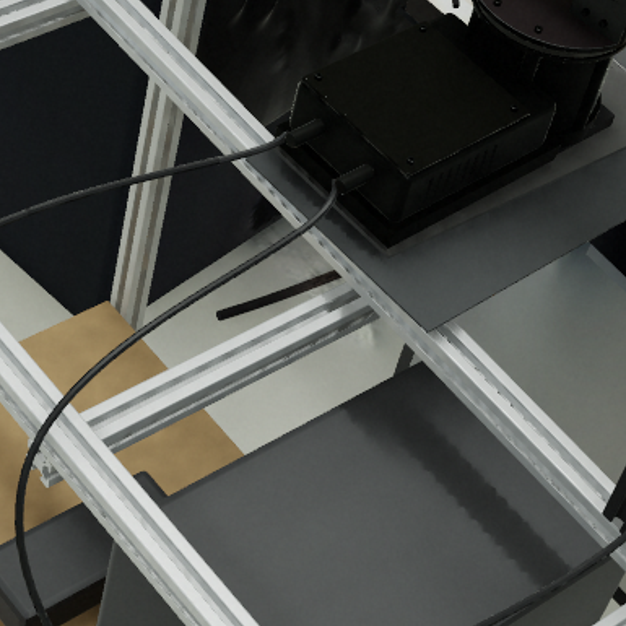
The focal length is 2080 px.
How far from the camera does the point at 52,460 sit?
1.026 m

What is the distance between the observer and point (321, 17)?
1630mm

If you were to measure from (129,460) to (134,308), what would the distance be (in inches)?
5.81

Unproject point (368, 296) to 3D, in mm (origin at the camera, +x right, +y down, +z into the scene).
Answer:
(30, -9, 1137)

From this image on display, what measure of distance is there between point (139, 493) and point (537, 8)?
1.163 ft

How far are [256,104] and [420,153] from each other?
1.882 ft

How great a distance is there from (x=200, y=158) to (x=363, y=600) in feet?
2.294

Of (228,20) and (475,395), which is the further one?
(228,20)

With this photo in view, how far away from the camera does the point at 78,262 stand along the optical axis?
1.731 m

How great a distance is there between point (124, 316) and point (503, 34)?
1.691ft

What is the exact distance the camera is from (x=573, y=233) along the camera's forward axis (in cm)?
115.9

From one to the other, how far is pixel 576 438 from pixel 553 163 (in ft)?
1.521

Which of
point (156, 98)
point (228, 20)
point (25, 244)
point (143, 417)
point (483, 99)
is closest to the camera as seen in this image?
point (143, 417)

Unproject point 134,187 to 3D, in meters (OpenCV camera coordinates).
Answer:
(-0.127, -0.089, 1.476)

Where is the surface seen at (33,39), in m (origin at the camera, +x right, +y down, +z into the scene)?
(-0.217, -0.212, 1.622)

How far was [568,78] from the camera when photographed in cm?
115.4

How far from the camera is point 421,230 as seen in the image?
1.129 metres

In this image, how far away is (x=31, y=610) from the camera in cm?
133.5

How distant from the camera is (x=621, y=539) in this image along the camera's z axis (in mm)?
996

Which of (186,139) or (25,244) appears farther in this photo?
(25,244)

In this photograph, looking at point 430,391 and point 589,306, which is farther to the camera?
point 589,306

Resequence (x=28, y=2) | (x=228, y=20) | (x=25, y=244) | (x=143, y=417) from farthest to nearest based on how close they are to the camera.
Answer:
(x=25, y=244)
(x=228, y=20)
(x=28, y=2)
(x=143, y=417)

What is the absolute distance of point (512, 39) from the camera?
1.136m
